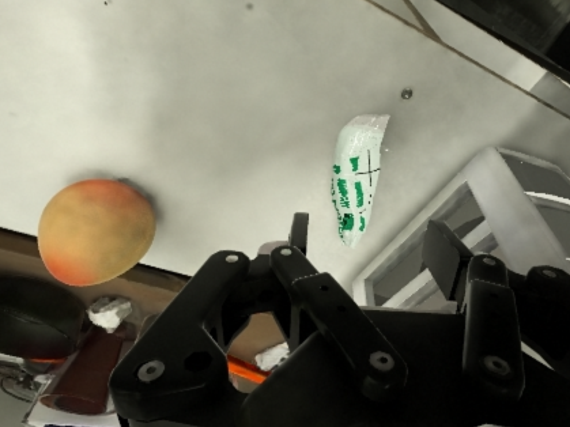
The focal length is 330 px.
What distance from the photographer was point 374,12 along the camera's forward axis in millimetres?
185

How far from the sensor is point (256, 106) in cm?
23.0

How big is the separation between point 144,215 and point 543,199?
10.95 inches

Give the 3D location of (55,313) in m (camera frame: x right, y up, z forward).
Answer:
(-0.330, -0.146, 0.514)

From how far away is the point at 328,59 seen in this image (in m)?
0.20

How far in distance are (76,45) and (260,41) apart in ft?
0.36

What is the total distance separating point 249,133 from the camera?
0.24 meters

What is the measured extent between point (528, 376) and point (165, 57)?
234 millimetres

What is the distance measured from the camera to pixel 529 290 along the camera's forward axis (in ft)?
0.35

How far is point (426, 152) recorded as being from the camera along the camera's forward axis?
0.24 m

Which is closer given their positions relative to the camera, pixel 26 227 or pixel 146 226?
pixel 146 226

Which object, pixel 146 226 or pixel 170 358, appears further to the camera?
pixel 146 226

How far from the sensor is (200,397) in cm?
7.1

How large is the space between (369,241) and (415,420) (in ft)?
0.83

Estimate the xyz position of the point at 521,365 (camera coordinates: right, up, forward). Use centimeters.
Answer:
(5.3, -3.4, 6.7)

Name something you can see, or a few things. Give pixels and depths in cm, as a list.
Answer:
- white plastic bag [354, 181]: 23.6 cm
- black frying pan [37, 317]: 49.1 cm
- peach [86, 212]: 24.3 cm

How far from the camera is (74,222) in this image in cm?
24.0
